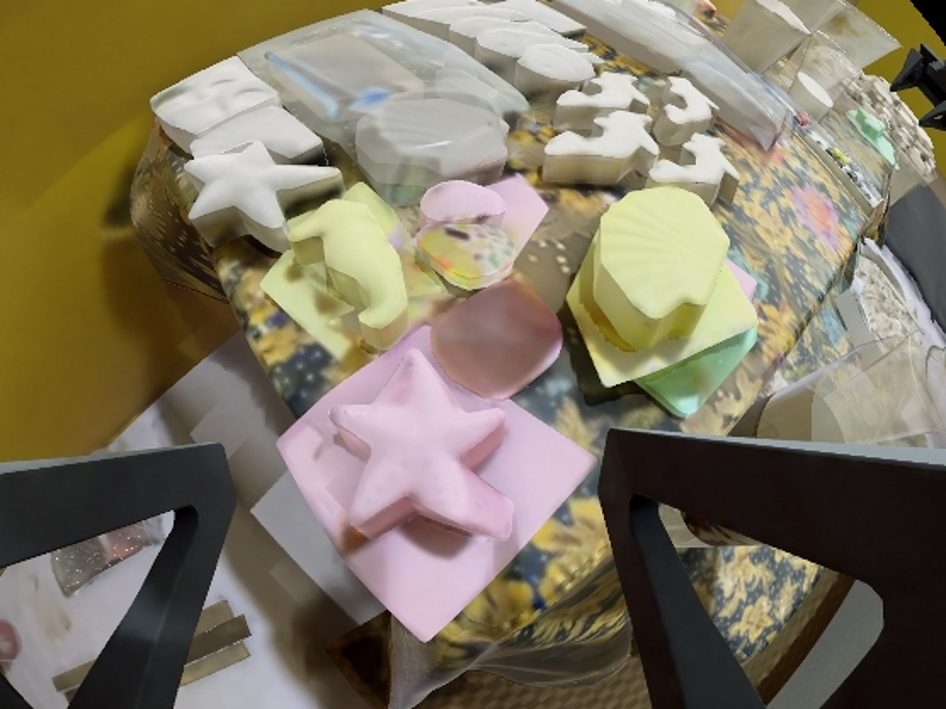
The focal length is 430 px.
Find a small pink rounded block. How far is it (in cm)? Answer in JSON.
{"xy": [455, 221], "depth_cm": 15.4}
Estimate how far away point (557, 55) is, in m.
0.183
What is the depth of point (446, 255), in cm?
15.1
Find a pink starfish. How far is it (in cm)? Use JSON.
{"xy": [451, 453], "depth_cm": 12.2}
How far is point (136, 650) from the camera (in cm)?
4.6
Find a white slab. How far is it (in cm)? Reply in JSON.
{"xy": [210, 87], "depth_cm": 17.4}
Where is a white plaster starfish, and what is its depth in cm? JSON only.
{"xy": [269, 191], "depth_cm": 15.3}
